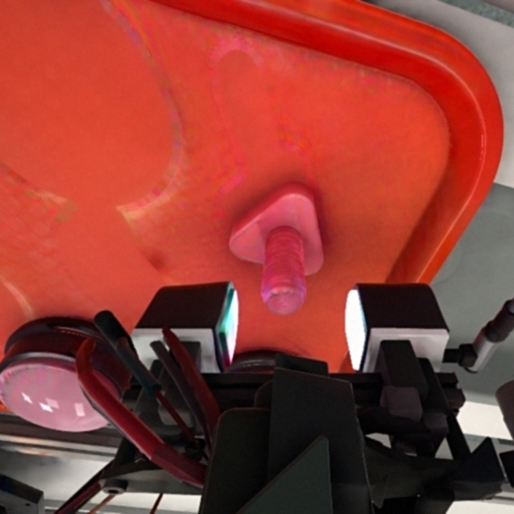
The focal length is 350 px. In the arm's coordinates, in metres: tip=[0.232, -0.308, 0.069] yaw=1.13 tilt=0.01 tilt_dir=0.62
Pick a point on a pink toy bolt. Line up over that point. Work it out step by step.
Pink toy bolt: at (283, 225)
Going straight down, the gripper lands at: (293, 241)
Gap right in the picture: about -0.005 m
Gap up in the picture: about 0.009 m
Picture right, in the arm's axes = (cos(yaw), sin(yaw)) = (cos(1.13), sin(1.13)) = (0.427, 0.904)
Picture up, in the arm's axes = (-sin(yaw), cos(yaw)) = (-0.904, 0.427)
Move = gap right * picture right + gap up * picture up = -0.005 * (0.427, 0.904) + 0.009 * (-0.904, 0.427) = (-0.010, -0.001) m
Goal = tip + move = (0.232, -0.308) + (-0.010, -0.001) = (0.222, -0.309) m
Length of the move = sqrt((-0.010)^2 + (-0.001)^2) = 0.010 m
Lined up already (within 0.02 m)? 0.010 < 0.02, so yes
